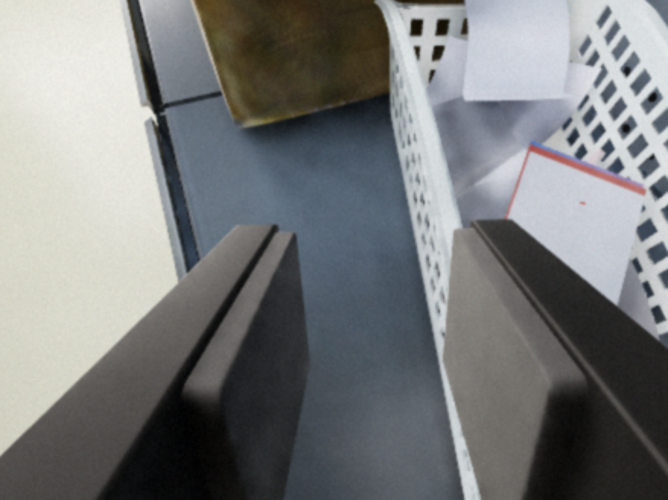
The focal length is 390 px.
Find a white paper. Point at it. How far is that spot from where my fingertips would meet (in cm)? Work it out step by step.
Where the fingertips would meet: pixel (375, 301), depth ≈ 6.7 cm
White paper: pixel (501, 9), depth ≈ 20.2 cm
Ahead = object depth - fingertip depth = 20.2 - 6.7 = 13.5 cm
Right of the fingertips ≈ 6.8 cm
Down from the fingertips ≈ -14.5 cm
Distance = sqrt(ahead^2 + right^2 + down^2) = sqrt(13.5^2 + 6.8^2 + (-14.5)^2) = 20.9 cm
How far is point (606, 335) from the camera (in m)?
0.033
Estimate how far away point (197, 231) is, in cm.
21.6
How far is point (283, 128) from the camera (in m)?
0.252
